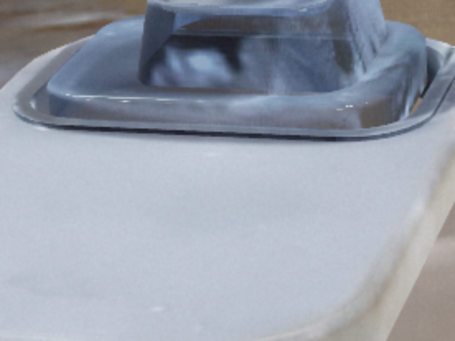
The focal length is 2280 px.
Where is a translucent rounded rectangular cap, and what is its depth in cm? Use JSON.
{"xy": [322, 43], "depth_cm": 41.9}
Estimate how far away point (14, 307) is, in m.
0.355
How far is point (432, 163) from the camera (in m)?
0.399
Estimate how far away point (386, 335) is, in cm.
35.9
